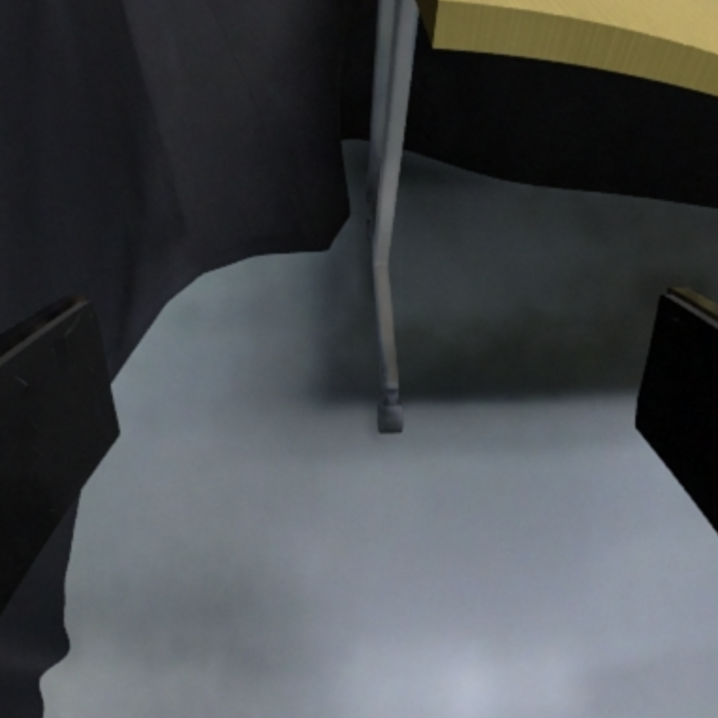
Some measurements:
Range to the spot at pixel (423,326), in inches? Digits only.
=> 40.3
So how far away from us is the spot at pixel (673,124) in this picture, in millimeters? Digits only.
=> 1079
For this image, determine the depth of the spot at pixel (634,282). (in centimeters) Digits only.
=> 111.4
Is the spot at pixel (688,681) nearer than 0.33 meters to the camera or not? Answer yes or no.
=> no
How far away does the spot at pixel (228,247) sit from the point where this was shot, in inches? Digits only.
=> 41.8
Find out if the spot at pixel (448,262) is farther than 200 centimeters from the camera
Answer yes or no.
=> no
